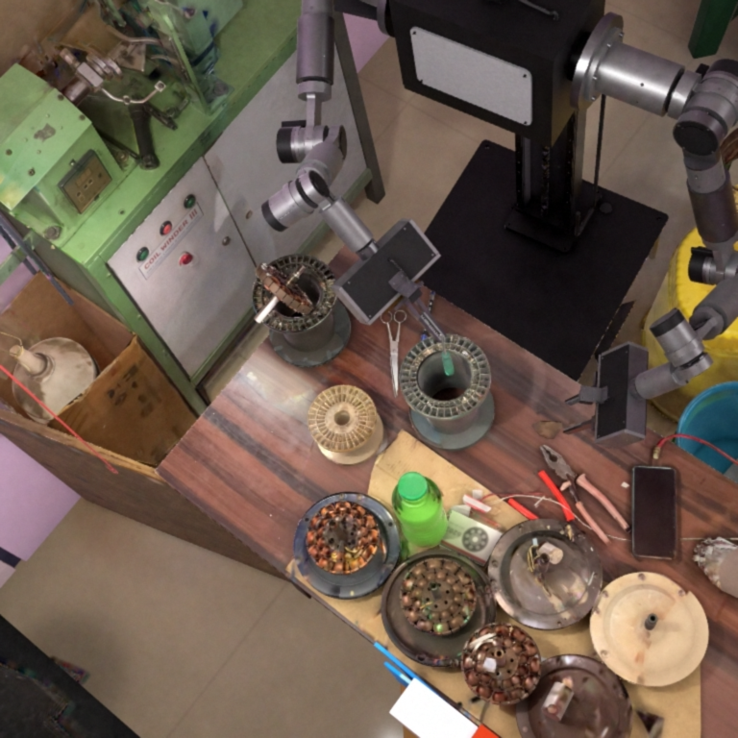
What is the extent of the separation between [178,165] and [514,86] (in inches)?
31.80

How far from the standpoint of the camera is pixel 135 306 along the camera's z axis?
2466 millimetres

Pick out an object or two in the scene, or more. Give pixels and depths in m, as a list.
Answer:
- black phone [651, 543]: 1.960 m
- large grey flanged cylinder [433, 424]: 2.064 m
- cream fan motor [658, 609]: 1.867 m

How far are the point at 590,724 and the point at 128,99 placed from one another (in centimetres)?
140.8

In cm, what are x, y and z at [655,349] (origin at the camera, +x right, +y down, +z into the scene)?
(68.6, -4.7, 272.5)

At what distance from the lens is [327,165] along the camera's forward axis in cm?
181.3

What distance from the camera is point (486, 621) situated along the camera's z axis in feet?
6.257

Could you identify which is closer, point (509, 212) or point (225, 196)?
point (225, 196)

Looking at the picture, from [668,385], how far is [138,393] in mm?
1344

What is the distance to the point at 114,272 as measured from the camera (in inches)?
92.37

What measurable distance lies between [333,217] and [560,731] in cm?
88.1

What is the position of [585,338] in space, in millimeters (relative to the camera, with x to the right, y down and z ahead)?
(494, -69, 2599)

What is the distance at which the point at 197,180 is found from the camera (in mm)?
2403

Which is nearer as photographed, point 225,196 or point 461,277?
point 225,196

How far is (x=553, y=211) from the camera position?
2.676 metres

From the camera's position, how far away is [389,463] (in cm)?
208.7

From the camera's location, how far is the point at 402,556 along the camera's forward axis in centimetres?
201.6
